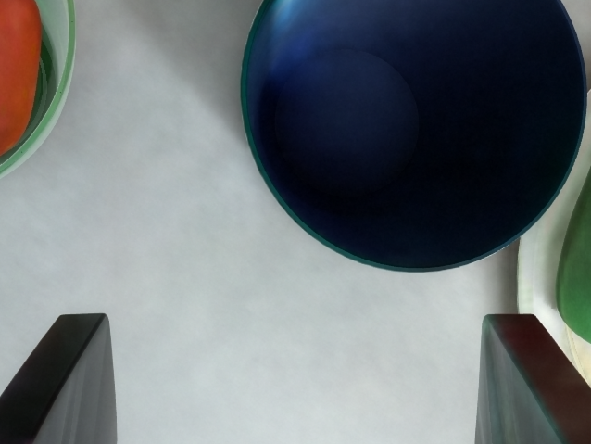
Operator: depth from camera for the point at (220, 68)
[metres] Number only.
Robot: 0.256
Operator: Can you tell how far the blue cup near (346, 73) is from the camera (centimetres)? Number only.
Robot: 25.3
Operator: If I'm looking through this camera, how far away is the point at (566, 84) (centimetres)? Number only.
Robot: 19.2
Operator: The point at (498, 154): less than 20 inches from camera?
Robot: yes
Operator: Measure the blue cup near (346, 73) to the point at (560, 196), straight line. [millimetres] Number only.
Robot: 74
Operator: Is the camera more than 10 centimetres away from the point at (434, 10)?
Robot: yes
